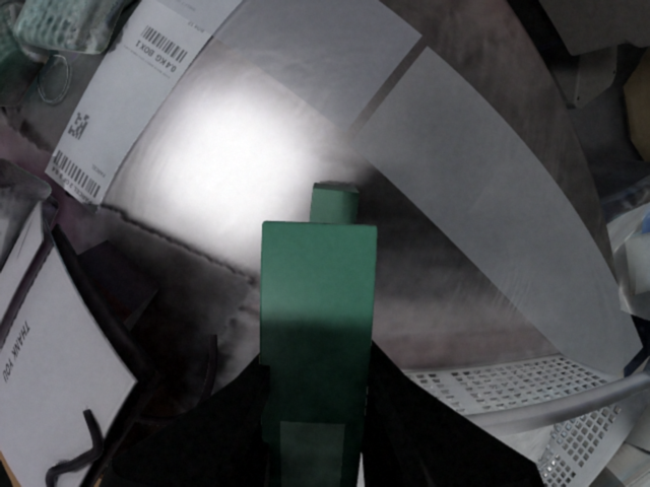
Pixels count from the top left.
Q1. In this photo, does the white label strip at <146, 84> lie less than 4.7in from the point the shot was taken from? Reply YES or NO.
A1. NO

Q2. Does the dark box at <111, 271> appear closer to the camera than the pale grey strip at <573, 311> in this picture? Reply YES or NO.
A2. YES

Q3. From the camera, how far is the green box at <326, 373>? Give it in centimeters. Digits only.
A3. 9

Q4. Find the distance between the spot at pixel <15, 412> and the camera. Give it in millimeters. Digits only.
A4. 129

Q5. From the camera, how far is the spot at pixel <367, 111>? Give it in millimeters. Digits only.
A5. 217

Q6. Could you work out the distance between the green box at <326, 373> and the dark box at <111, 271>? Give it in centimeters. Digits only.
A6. 21

